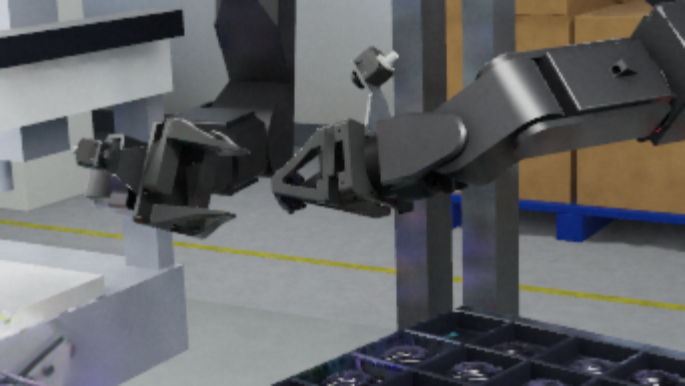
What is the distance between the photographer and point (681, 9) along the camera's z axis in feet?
3.626

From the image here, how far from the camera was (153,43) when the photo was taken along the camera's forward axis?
191.7 cm

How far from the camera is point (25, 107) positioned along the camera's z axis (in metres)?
1.701

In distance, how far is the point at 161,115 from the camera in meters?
1.980

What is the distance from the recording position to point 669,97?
1091 mm

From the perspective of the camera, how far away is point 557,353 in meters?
1.063

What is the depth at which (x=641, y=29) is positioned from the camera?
111.9cm

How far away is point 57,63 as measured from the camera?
1.746 metres

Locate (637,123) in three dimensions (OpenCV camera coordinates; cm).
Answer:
(24.6, -5.8, 109.3)

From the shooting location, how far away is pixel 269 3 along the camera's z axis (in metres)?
1.549

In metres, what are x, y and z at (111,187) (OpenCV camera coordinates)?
(-0.230, -0.006, 1.300)
